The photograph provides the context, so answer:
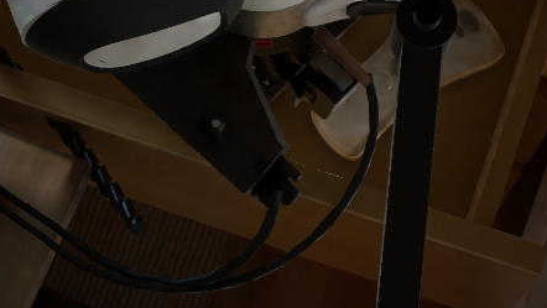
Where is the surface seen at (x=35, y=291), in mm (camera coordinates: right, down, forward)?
(-133, 77, 1144)

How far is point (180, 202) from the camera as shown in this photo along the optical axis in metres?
1.306

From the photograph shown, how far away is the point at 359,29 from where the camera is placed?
135.5 cm

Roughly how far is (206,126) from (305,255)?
0.276m

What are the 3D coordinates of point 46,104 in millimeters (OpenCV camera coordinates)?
(-130, -28, 1165)

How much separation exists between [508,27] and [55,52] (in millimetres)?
457

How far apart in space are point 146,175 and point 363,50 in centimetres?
18.9

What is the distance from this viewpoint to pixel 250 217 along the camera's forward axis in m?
1.272

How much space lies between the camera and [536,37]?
1.248 metres

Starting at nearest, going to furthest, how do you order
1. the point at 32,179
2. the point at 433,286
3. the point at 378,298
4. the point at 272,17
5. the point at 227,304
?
the point at 378,298 < the point at 272,17 < the point at 32,179 < the point at 433,286 < the point at 227,304

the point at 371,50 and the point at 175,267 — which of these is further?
the point at 175,267

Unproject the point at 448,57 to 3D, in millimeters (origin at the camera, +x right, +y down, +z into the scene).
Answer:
(114, -63, 1324)

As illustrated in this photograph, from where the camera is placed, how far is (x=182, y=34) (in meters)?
0.993

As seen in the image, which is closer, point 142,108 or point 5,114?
point 5,114

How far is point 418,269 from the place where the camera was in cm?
73.8

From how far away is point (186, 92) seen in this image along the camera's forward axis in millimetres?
1089

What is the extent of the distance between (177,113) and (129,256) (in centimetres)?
79.0

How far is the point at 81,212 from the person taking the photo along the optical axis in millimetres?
1875

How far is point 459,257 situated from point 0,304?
10.32 inches

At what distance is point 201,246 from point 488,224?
67.6cm

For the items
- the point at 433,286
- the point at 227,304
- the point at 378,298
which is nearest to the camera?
the point at 378,298

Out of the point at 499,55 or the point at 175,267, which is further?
the point at 175,267

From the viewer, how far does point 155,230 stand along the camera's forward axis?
73.70 inches
